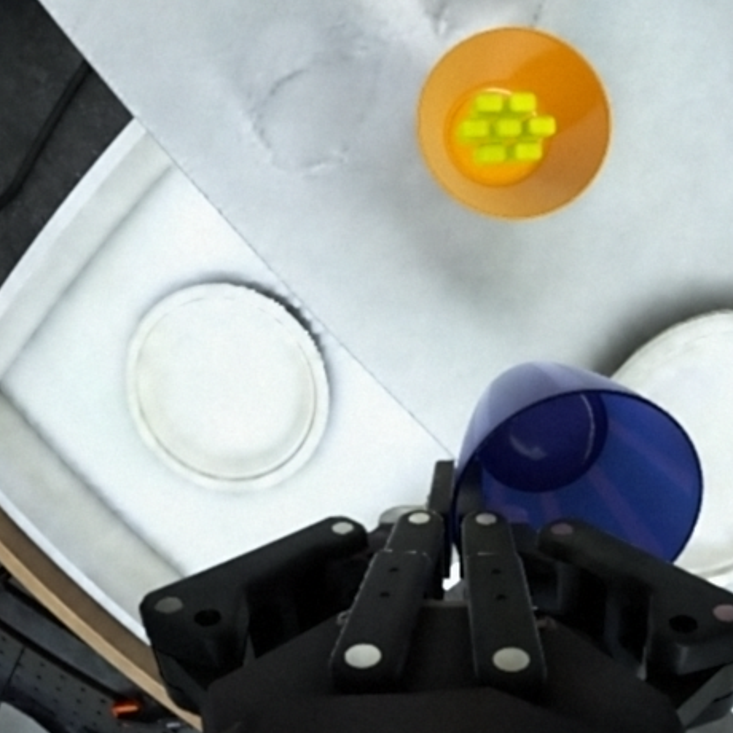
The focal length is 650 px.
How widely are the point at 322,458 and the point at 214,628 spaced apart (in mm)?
429

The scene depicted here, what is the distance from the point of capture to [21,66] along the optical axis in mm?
1158

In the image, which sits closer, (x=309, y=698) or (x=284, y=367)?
(x=309, y=698)

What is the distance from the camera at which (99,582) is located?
503 mm

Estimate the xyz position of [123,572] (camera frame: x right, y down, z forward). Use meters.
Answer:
(-0.221, 0.183, 0.534)

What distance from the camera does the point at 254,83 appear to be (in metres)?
0.316

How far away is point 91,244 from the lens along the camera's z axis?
493mm

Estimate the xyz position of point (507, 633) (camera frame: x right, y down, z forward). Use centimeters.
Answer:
(2.3, 4.8, 10.6)

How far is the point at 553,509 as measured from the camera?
24.0cm

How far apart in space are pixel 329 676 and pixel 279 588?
0.036m

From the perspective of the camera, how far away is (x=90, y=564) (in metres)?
0.509

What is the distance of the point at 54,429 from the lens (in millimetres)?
565

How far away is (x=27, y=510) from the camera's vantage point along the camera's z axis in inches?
19.41

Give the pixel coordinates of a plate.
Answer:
(247, 408)

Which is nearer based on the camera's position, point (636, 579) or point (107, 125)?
point (636, 579)

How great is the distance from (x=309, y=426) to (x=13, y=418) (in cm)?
29.0

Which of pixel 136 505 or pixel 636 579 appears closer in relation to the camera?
pixel 636 579

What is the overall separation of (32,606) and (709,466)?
649mm
